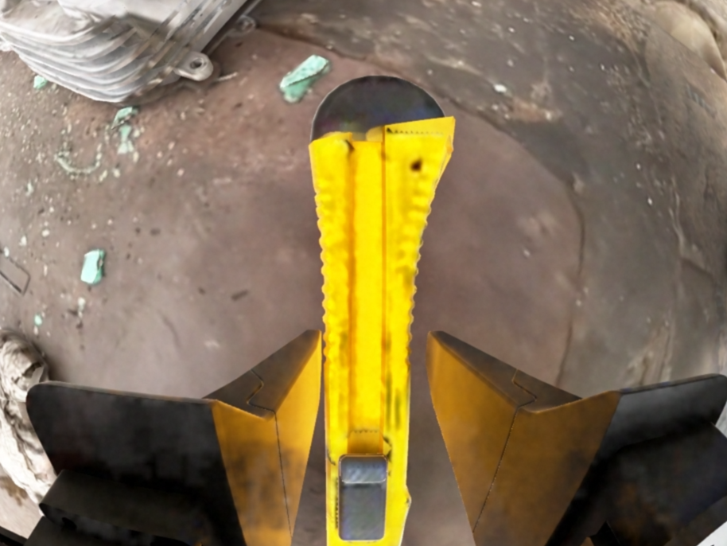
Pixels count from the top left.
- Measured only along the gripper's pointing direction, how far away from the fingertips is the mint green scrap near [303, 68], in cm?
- For the fingertips to be even with the mint green scrap near [303, 68], the arm must advance 8.3 centimetres.
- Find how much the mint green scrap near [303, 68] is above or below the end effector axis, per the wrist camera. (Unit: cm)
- The TCP, moving up or down in the tool frame to center on the mint green scrap near [303, 68], needs to go 9.5 centimetres up.
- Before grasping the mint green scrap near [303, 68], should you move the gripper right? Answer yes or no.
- No
